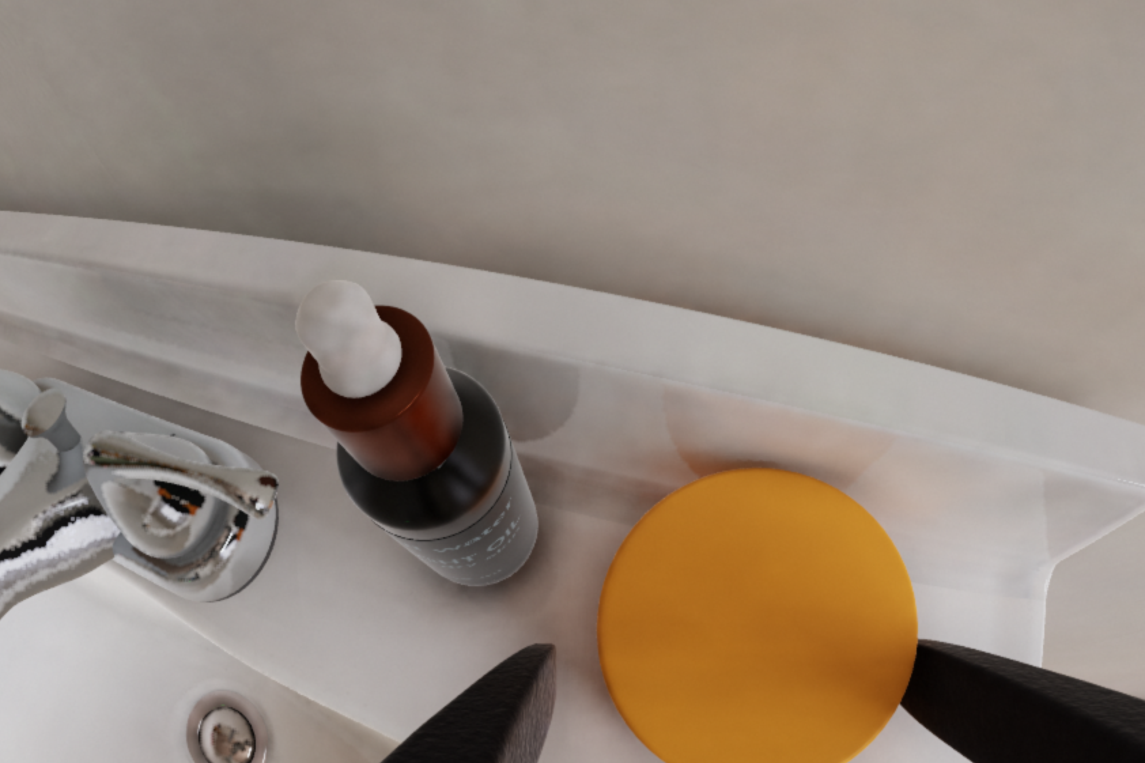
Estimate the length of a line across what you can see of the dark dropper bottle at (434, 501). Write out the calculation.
Physical size ≈ 3.1 cm
Edges: (388, 534), (513, 446)
Size in pixels = sqrt((513 - 388)^2 + (534 - 446)^2) = 153 px
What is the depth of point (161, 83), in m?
0.12
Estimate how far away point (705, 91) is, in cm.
9.8
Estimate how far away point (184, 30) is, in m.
0.10
